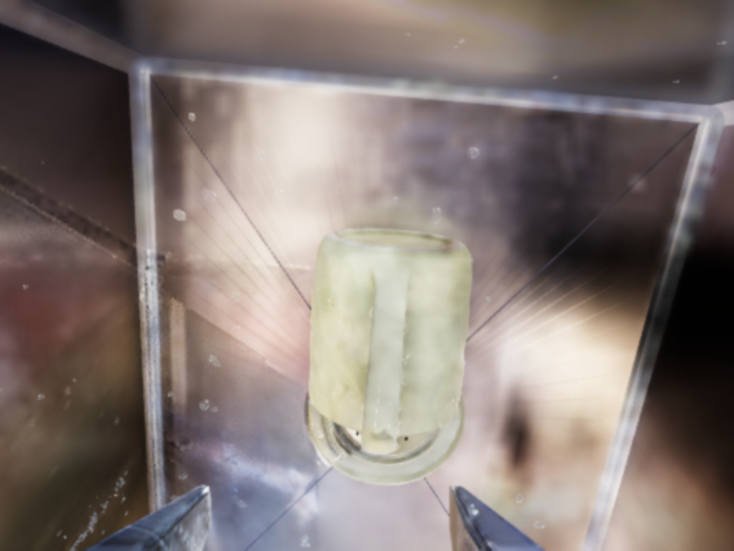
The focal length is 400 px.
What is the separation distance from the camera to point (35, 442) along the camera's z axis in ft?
0.642

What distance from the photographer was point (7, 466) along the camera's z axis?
7.15 inches

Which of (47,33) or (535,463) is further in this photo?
(535,463)

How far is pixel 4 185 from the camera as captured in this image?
167 mm

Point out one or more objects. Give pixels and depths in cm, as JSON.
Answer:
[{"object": "light green mug", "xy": [411, 376], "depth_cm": 18.7}]

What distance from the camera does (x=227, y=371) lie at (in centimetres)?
28.8

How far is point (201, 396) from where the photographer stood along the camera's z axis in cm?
29.4

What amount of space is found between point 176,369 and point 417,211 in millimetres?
203

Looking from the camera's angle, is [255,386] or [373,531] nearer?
[255,386]

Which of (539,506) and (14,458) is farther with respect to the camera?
(539,506)

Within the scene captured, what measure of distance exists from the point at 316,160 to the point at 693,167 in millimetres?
226

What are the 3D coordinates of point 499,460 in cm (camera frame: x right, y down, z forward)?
(9.7, 13.6, 29.5)

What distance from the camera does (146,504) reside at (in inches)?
12.00

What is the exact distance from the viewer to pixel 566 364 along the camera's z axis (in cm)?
27.3

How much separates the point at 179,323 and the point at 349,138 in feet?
0.559

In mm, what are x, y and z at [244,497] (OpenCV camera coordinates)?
(-95, 173, 314)

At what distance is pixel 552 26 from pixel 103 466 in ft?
1.062

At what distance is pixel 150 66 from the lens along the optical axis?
0.240 m
